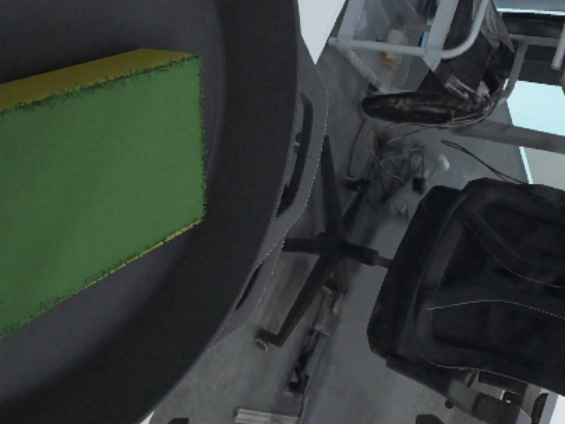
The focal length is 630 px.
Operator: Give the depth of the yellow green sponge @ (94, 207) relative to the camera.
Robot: 0.2 m
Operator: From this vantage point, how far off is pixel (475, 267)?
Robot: 1.5 m
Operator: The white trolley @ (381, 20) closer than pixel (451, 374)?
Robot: Nope
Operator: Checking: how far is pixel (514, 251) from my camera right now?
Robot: 1.5 m
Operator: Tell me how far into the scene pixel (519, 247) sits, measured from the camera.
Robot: 1.5 m
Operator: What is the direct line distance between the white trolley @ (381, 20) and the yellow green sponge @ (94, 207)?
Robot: 1.9 m
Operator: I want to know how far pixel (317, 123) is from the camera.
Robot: 0.3 m
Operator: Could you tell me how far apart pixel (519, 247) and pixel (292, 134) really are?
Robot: 1.3 m
